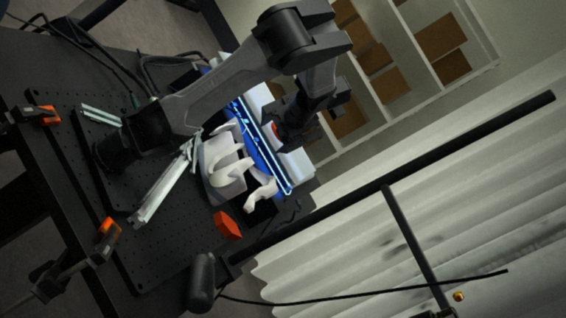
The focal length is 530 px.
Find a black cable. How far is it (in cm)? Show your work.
Position in the image: (117, 63)
Opposite edges: (68, 17), (152, 96)
Span in the image = √((152 − 68)² + (96 − 17)²) = 115 px
True span ≈ 23.5 cm
Distance from the camera = focal length × true span / span in the image = 530 × 23.5 / 115 = 108.3 cm
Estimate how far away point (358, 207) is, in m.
2.680
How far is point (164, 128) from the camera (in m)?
0.859
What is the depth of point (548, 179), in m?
2.288
